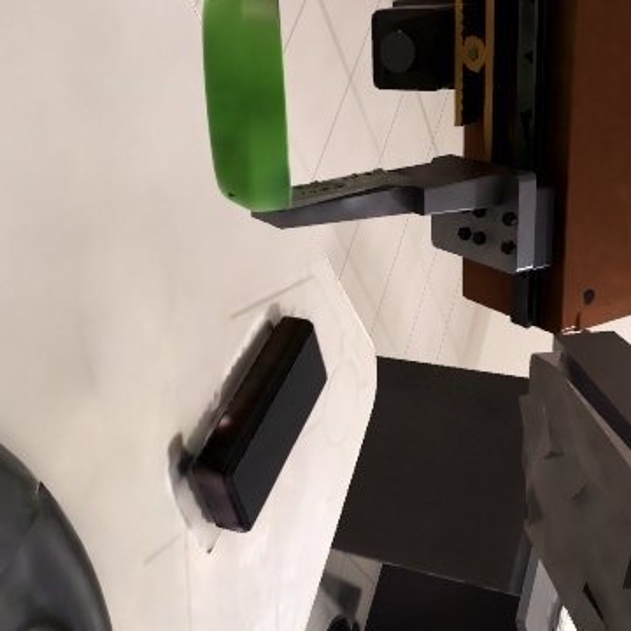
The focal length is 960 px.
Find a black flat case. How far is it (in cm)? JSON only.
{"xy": [263, 409], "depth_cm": 61.0}
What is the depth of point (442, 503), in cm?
198.3
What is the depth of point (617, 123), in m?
0.26
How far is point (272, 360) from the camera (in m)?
0.64
